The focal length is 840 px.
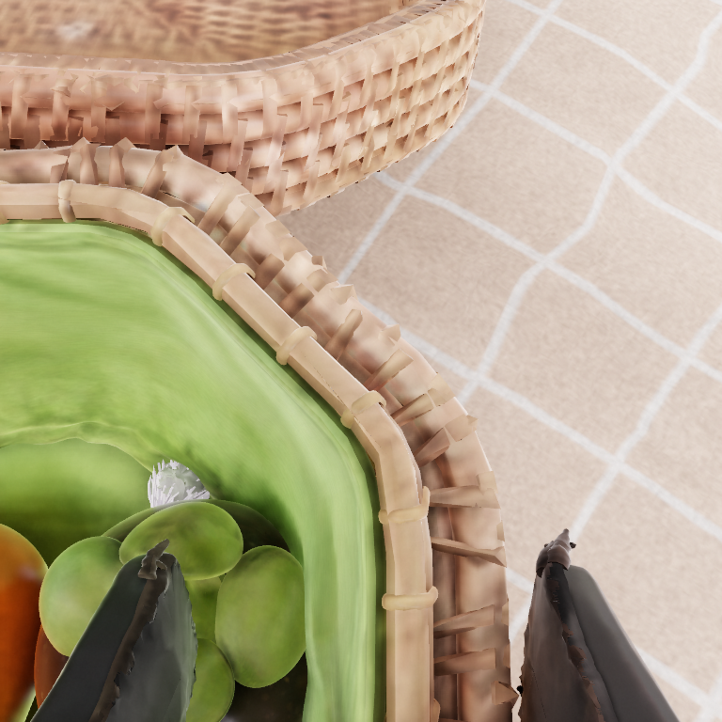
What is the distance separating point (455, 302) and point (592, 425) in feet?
0.17

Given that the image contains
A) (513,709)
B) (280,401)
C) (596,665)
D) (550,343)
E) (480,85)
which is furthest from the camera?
(480,85)

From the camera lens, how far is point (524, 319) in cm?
23.8

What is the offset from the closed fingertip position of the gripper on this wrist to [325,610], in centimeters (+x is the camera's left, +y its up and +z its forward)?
(0.5, -0.6, 1.5)

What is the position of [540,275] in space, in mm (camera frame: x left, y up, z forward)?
(-52, 25, 243)

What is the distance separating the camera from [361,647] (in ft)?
0.31

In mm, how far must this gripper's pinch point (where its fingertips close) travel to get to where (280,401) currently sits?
31

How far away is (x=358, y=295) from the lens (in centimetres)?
24.1

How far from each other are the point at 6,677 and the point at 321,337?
10.9 centimetres

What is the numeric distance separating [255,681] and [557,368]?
125 millimetres

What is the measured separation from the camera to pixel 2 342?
0.16 m

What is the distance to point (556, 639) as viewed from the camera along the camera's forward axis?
0.09m

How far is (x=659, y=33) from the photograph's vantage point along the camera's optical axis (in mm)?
269

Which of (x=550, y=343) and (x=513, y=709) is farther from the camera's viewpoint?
(x=550, y=343)

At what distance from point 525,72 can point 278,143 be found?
141 mm

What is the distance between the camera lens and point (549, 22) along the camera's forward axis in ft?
0.89

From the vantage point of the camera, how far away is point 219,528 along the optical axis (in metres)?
0.15

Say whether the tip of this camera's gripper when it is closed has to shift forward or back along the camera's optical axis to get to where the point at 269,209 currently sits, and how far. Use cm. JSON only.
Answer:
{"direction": "forward", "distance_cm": 5.4}

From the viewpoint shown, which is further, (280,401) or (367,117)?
(367,117)

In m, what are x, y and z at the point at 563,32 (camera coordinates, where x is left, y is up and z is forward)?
(-0.065, 0.105, 0.269)

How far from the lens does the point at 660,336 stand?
0.24m

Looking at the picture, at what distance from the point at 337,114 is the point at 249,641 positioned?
96mm

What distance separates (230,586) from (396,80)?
0.10 metres

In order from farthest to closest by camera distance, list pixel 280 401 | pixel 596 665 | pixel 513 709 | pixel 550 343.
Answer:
1. pixel 550 343
2. pixel 513 709
3. pixel 280 401
4. pixel 596 665

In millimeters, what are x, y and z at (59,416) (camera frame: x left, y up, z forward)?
(70, -13, 194)

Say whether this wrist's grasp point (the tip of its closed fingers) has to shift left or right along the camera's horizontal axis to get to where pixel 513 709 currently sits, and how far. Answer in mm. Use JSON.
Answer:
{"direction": "right", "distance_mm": 38}

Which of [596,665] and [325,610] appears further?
[325,610]
